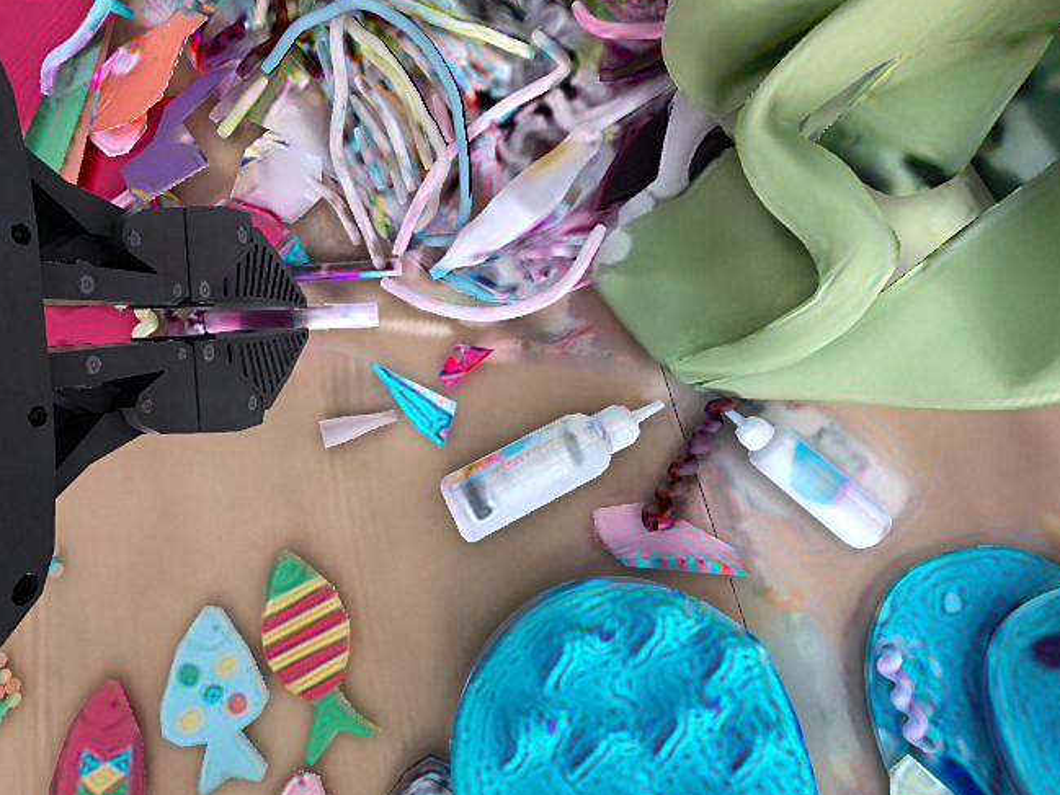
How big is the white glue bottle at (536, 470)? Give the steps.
Real size: about 7.7 cm
Edges: (452, 512), (607, 435)
Size in the image = sqrt((607 - 452)^2 + (512 - 435)^2) = 173 px
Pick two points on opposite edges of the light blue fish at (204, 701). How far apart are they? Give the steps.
Real size: about 4.3 cm
Edges: (161, 700), (265, 703)
Size in the image = sqrt((265 - 161)^2 + (703 - 700)^2) = 104 px
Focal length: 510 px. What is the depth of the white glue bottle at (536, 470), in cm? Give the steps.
Depth = focal length * real size / size in the image = 510 * 7.7 / 173 = 22.7 cm
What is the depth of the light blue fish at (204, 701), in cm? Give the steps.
Depth = focal length * real size / size in the image = 510 * 4.3 / 104 = 21.1 cm
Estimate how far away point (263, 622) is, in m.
0.223
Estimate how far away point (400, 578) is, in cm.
23.5
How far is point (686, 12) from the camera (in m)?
0.182
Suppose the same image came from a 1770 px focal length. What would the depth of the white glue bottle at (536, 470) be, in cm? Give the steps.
Depth = focal length * real size / size in the image = 1770 * 7.7 / 173 = 78.8 cm
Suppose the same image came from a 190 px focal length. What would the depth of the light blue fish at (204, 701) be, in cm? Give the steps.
Depth = focal length * real size / size in the image = 190 * 4.3 / 104 = 7.9 cm
